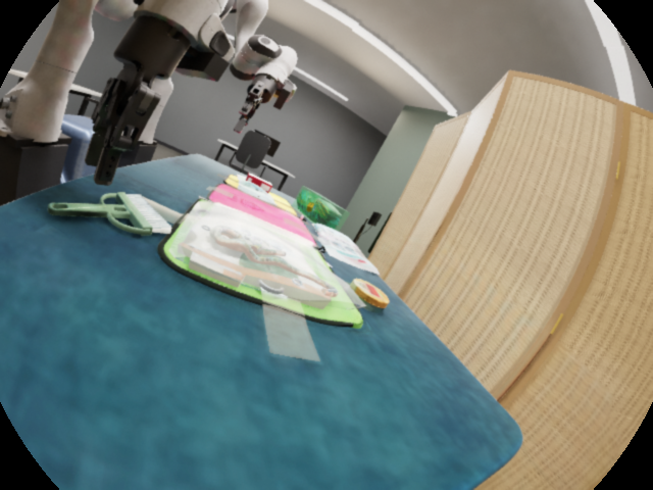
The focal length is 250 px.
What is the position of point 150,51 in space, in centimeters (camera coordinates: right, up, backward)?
(-16.0, 17.6, -13.7)

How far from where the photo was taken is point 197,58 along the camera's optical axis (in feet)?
0.650

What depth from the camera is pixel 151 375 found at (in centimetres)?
11.2

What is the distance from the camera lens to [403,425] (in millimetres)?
179

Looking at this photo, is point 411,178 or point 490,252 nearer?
point 490,252

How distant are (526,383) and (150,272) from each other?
0.835m

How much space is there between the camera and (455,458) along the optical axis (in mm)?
150

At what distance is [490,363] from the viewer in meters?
0.551

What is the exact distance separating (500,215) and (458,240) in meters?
0.163

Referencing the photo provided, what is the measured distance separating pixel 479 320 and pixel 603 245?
0.448 metres

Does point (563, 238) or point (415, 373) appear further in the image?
point (563, 238)

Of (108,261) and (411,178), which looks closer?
(108,261)

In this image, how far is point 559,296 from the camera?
45.5cm

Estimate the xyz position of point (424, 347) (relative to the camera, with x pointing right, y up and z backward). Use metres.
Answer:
(0.166, -0.173, -0.374)

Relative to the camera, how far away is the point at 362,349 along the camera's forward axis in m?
0.279

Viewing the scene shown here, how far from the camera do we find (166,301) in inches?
7.00

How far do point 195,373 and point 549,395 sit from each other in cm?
78.7

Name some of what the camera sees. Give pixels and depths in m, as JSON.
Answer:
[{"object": "light green brush", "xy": [138, 216], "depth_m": 0.241}, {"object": "clear bag", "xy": [287, 267], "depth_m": 0.305}]
